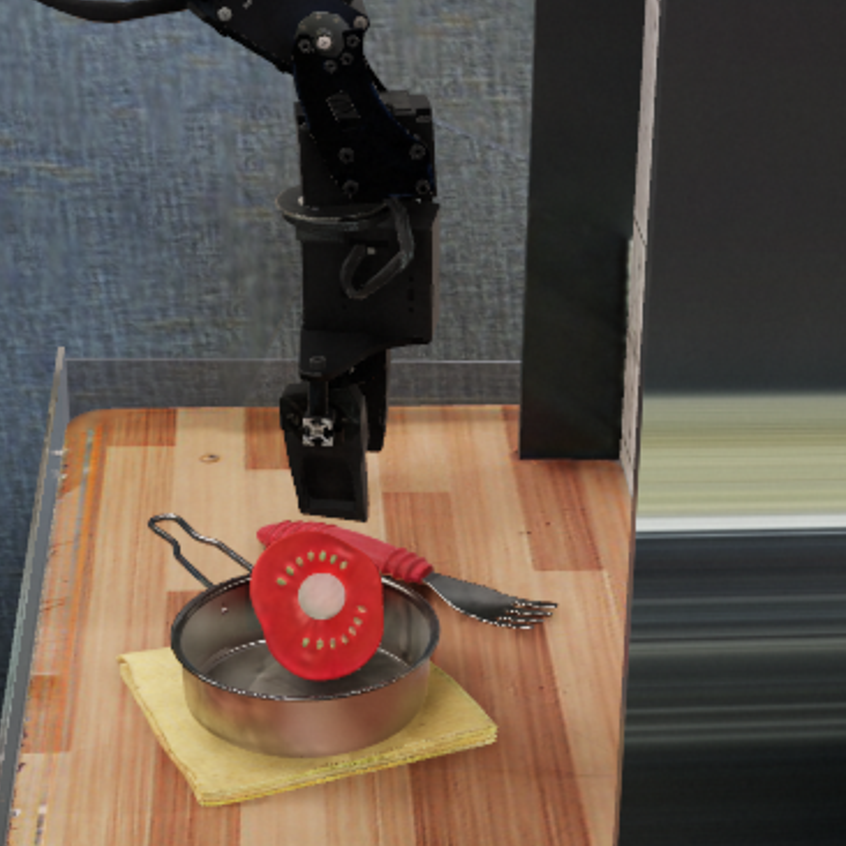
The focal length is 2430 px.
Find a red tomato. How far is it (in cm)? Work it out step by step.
Position in the image: (303, 590)
Endpoints: (316, 531), (316, 678)
Span in the image = 678 - 531 = 147 px
Physical span: about 5.6 cm
Depth = focal length * physical span / span in the image = 2430 * 5.6 / 147 = 92.6 cm
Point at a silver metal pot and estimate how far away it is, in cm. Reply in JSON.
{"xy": [216, 659], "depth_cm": 93.5}
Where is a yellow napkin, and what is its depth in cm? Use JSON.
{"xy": [195, 750], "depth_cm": 88.2}
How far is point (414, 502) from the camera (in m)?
1.077
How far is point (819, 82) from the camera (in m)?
0.698
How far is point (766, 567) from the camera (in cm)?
76.9
